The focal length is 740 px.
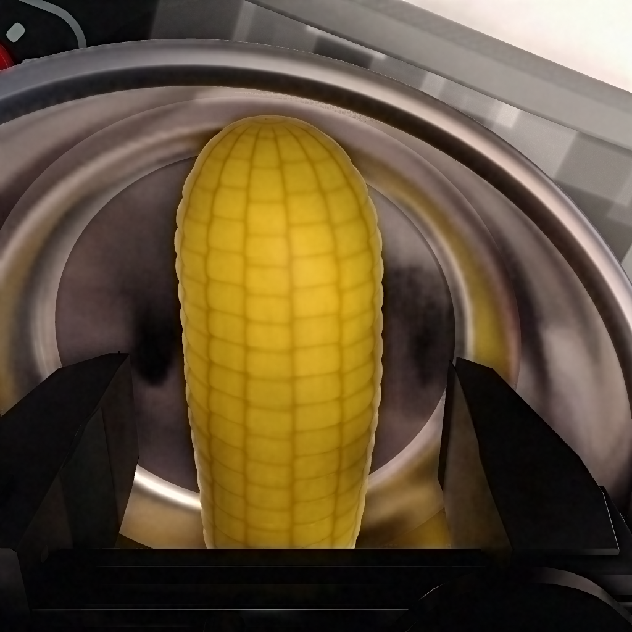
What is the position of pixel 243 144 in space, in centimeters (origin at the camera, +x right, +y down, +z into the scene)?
(-1.0, -2.3, 9.7)

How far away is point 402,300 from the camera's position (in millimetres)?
136

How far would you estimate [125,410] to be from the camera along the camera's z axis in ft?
0.41

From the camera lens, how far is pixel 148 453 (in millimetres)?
152

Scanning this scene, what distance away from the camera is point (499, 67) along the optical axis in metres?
0.12

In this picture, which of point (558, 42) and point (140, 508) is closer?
point (558, 42)

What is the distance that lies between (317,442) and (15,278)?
6.2 centimetres

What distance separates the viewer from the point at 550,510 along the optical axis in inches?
3.38

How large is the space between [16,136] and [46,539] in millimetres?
51

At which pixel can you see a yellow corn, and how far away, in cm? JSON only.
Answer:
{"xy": [274, 187], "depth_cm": 9.6}

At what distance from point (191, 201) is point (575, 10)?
6.9cm

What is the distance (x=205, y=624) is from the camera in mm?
80

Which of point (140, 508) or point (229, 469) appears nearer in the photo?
point (229, 469)

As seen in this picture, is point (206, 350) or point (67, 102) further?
point (206, 350)

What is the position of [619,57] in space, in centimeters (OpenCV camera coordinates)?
(5.0, -4.2, 12.2)

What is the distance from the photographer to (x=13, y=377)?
0.14 metres

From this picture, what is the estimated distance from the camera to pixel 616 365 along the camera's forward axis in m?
0.09

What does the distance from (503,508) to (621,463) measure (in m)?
0.03
